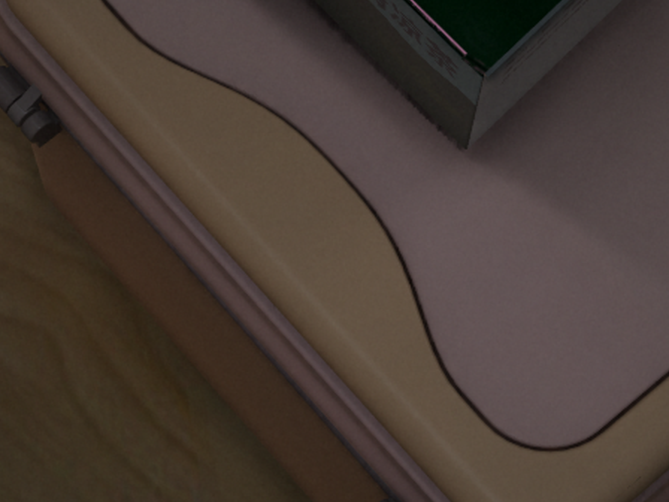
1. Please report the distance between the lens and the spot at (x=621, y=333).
29.1 in
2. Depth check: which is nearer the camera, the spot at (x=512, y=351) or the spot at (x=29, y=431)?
the spot at (x=512, y=351)
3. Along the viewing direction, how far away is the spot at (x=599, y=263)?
29.3 in
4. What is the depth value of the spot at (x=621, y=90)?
29.9 in
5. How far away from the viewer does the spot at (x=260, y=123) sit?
29.6 in
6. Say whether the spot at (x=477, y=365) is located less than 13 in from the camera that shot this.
no
